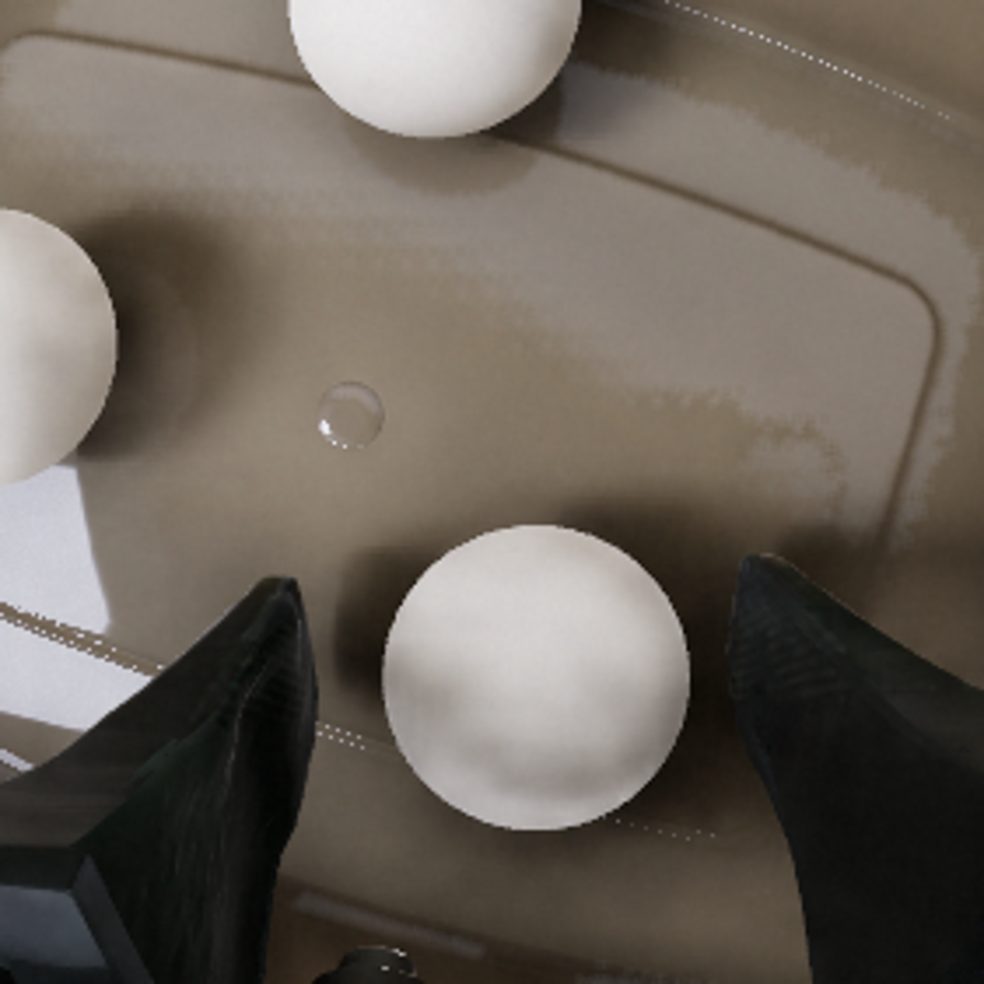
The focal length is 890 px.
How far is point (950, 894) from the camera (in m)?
0.06
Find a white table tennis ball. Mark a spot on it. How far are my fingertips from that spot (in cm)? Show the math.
Where the fingertips would meet: pixel (526, 621), depth ≈ 12.3 cm
White table tennis ball: pixel (583, 670), depth ≈ 9.7 cm
Ahead = object depth − fingertip depth = 9.7 − 12.3 = -2.6 cm
Right of the fingertips ≈ 0.6 cm
Down from the fingertips ≈ 0.2 cm
Distance = √(ahead² + right² + down²) = √((-2.6)² + 0.6² + 0.2²) = 2.7 cm
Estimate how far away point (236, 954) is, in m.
0.09
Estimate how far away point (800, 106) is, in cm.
13.2
